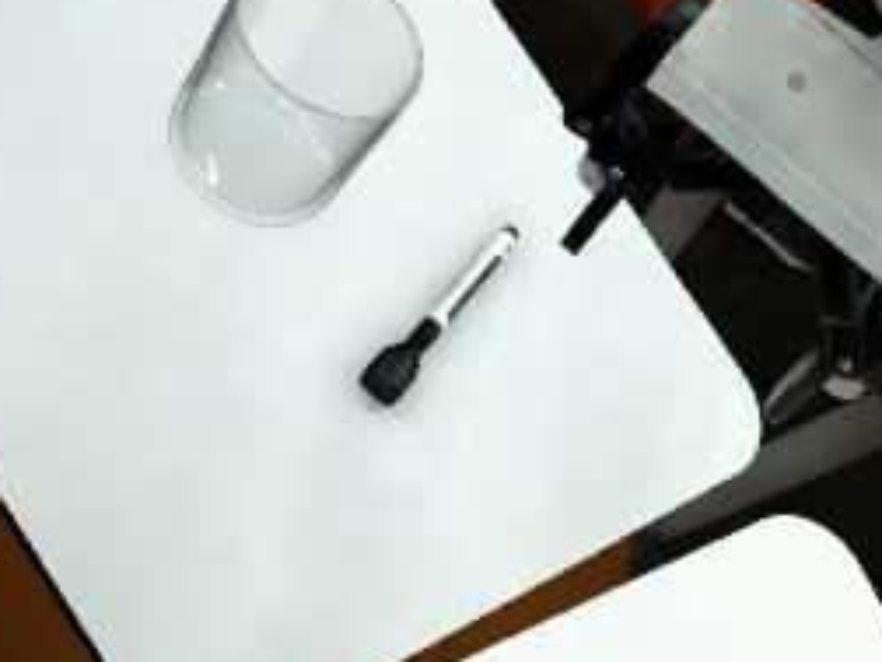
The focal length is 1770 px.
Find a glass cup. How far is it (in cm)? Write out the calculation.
Pixel: (264, 106)
Edges: (213, 28), (370, 153)
Span in the image = √((370 − 213)² + (153 − 28)²) = 201 px
Physical span ≈ 7.8 cm
Distance = focal length × physical span / span in the image = 1770 × 7.8 / 201 = 68.7 cm
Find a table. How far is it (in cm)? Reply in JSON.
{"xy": [162, 429], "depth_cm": 68.9}
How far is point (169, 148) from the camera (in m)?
0.749
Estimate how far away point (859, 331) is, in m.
0.578
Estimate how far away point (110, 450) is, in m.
0.674
